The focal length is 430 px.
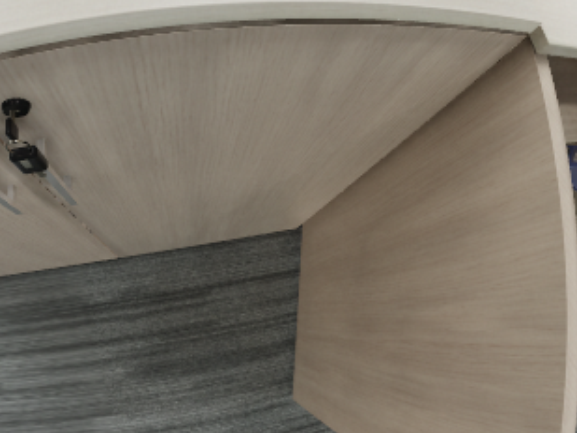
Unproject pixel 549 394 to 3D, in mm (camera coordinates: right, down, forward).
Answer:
(199, 136, 269)

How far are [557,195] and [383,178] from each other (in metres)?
0.350

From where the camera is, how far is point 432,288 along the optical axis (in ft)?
1.534

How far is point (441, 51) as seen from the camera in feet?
1.076

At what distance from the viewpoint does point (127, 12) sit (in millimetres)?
213

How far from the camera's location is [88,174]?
0.427 metres

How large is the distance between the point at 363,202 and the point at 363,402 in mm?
319

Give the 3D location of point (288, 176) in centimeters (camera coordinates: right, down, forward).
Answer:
(0.0, -5.7, 60.9)

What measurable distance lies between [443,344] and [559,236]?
0.189 meters

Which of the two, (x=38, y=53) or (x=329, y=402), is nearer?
(x=38, y=53)

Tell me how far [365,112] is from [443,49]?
0.123 metres

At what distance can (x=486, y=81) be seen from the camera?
39.6 cm

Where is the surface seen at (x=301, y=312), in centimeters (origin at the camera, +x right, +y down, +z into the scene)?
(3.1, 22.7, 100.7)

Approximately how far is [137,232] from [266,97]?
486 millimetres

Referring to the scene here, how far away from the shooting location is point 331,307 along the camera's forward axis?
31.60 inches

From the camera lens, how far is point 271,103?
0.369 m

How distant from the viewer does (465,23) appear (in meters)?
0.291

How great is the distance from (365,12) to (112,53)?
165mm

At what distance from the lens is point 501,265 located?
0.355m
